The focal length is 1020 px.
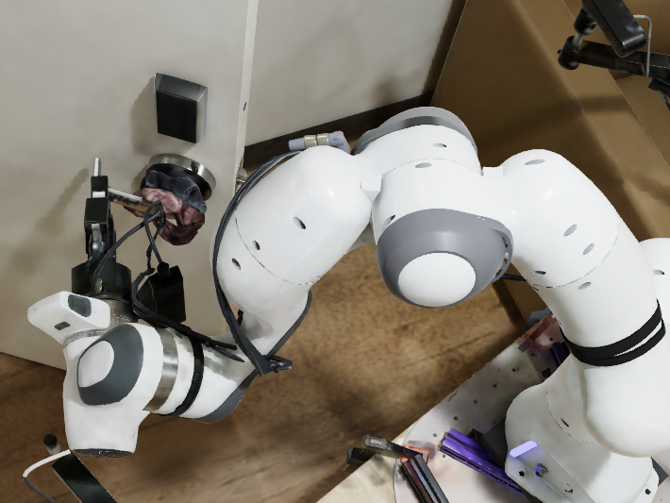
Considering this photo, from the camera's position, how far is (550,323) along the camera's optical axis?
58.96 inches

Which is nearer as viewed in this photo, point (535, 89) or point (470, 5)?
point (535, 89)

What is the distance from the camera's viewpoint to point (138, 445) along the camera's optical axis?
2125mm

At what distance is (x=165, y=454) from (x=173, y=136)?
42.38 inches

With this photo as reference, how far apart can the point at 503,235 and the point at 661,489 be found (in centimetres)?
71.3

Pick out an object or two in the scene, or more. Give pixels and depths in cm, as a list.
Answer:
- dark scrunchie (151,176): 128.9 cm
- mauve scrunchie (186,221): 128.9 cm

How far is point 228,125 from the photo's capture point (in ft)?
3.958

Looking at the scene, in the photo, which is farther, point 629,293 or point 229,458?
point 229,458

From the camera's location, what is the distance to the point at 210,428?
85.09 inches

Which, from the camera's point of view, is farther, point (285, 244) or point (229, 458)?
point (229, 458)

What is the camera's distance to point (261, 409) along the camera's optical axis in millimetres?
2195

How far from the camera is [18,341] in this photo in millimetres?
2078

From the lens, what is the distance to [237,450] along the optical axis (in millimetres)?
2147

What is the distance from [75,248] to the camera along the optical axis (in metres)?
1.617

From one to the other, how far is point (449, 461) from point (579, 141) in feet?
2.285

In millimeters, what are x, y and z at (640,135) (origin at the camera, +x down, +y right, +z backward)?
(-203, 535, -1786)

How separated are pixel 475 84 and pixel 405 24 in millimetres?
213

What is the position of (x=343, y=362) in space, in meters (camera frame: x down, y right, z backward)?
(0.248, 0.018, -2.268)
